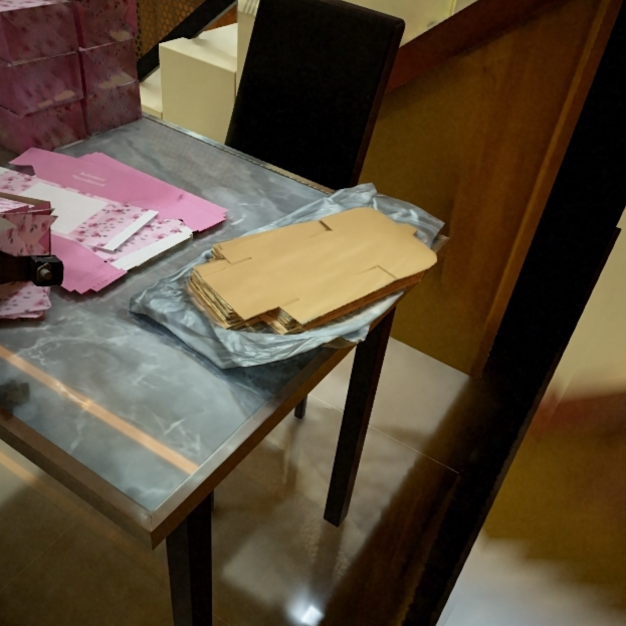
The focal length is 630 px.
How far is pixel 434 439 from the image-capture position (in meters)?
1.605

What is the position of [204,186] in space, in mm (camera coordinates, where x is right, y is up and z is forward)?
(-171, 200, 1013)

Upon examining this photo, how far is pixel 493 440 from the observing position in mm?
1622

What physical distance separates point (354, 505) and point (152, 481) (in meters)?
0.926

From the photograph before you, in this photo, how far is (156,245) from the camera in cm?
85.5

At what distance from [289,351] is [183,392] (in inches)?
4.91

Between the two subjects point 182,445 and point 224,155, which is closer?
point 182,445

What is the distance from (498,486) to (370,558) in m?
0.384

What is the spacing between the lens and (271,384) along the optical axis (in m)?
0.693

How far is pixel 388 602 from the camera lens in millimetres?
1263

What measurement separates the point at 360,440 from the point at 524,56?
850 mm

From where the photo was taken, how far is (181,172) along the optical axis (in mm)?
1041

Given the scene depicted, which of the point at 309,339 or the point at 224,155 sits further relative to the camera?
the point at 224,155

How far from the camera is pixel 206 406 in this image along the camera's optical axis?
2.165ft

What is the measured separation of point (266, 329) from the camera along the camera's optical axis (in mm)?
759

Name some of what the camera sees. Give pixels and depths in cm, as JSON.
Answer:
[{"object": "pink box", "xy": [15, 95], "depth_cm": 95.9}, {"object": "pink floral flat cardboard", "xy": [95, 215], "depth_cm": 89.5}, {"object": "grey plastic bag", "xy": [216, 345], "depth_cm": 71.7}]

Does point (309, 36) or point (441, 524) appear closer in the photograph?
point (309, 36)

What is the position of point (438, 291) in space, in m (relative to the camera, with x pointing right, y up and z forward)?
(0.341, 0.057, 1.717)
